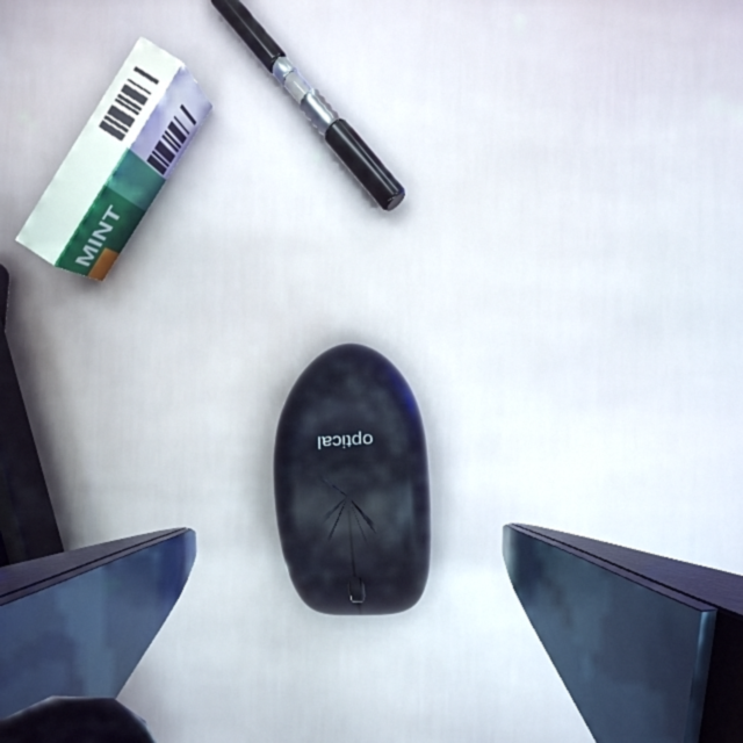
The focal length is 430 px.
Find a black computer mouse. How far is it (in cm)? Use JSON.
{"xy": [377, 467], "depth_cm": 14.8}
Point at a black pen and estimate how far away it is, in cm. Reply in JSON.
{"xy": [282, 67], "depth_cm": 17.9}
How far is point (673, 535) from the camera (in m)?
0.18
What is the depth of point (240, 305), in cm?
18.9
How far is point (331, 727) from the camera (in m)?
0.19
